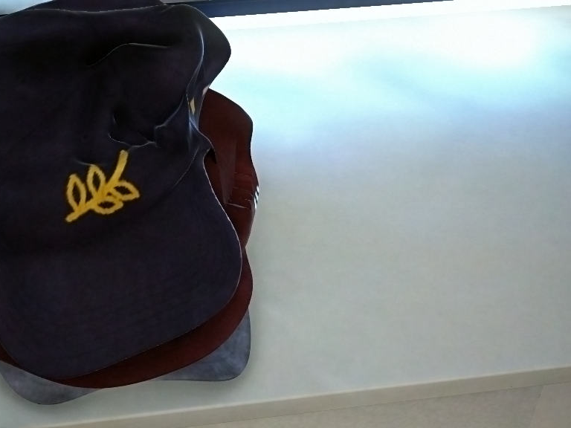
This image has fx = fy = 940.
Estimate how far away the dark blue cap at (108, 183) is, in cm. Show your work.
Real span ≈ 22.2 cm
Endpoints: (22, 9), (182, 334)
Span in the image = √((182 − 22)² + (334 − 9)²) = 362 px
Depth = focal length × real span / span in the image = 940 × 22.2 / 362 = 57.6 cm
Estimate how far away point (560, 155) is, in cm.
73.0
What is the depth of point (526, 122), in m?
0.764
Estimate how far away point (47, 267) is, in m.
0.527
